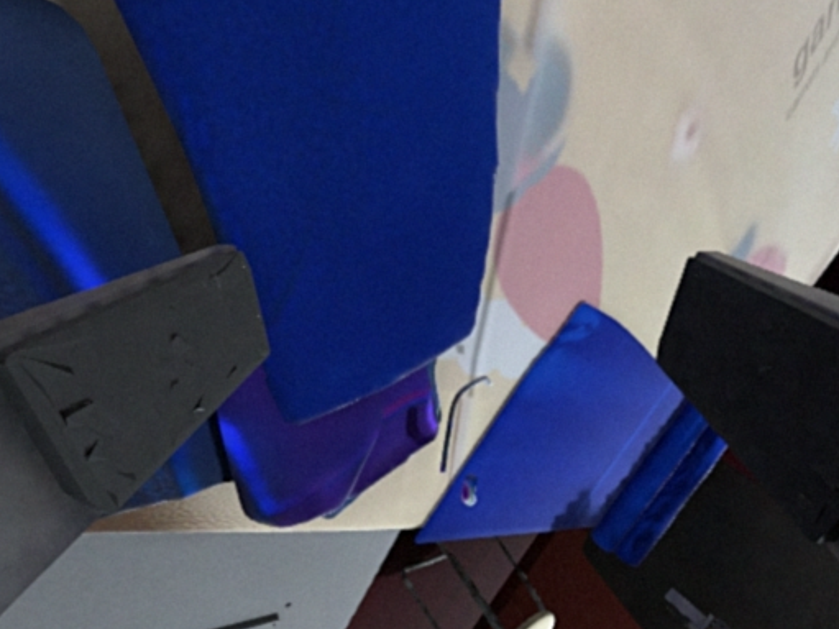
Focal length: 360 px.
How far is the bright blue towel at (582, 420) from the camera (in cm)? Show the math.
True size ≈ 29.7 cm
Edges: (498, 535), (640, 343)
Size in pixels = √((640 - 498)² + (535 - 343)²) = 239 px
Distance from the camera = focal length × true size / size in pixels = 360 × 29.7 / 239 = 44.7 cm
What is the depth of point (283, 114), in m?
0.125
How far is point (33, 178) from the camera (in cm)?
11.1
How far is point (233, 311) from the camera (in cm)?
7.1
